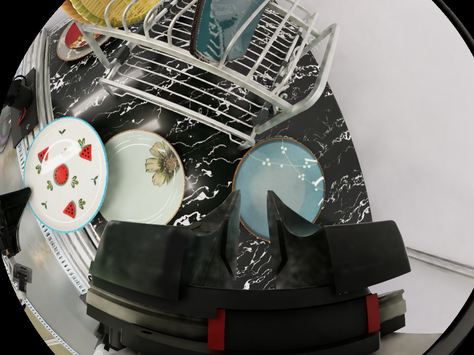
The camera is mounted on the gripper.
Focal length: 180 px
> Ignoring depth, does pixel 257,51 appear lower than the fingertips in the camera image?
no
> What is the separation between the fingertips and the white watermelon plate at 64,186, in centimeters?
34.2 cm
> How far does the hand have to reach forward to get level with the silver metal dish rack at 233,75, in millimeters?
95 mm
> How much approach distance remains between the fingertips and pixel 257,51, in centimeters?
40.2 cm
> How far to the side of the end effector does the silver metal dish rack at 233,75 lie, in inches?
left 0.7 in
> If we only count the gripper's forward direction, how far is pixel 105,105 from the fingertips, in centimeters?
20.9 cm
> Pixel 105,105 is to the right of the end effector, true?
no
